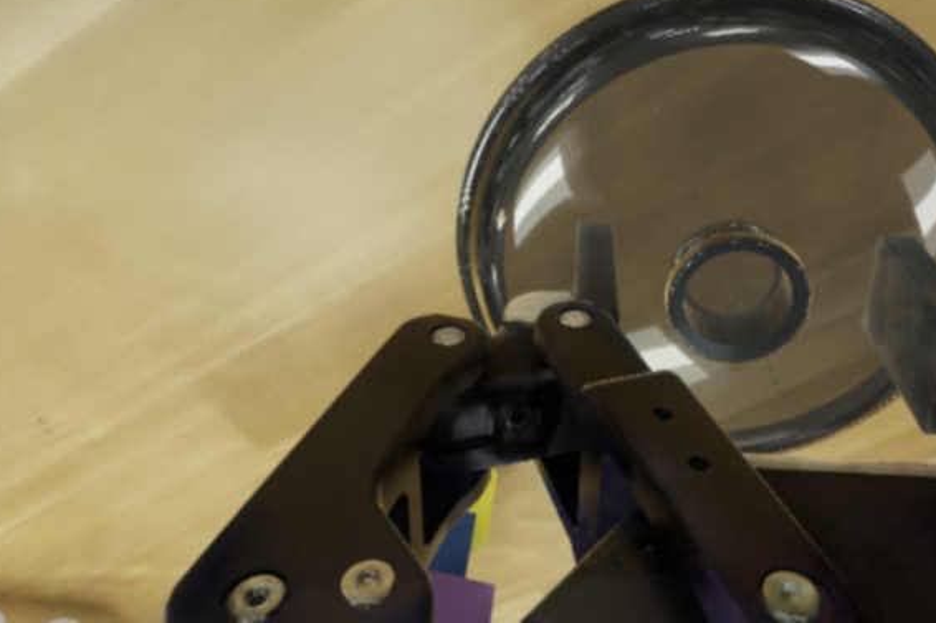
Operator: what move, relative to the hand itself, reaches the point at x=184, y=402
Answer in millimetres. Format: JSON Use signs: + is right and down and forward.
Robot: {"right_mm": -138, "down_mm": 53, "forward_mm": 18}
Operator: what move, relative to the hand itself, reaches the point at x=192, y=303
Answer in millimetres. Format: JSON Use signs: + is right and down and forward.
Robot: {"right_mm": -130, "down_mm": 23, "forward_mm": 18}
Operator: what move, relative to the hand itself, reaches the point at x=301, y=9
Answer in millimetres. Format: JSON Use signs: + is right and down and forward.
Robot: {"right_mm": -93, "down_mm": -49, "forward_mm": 19}
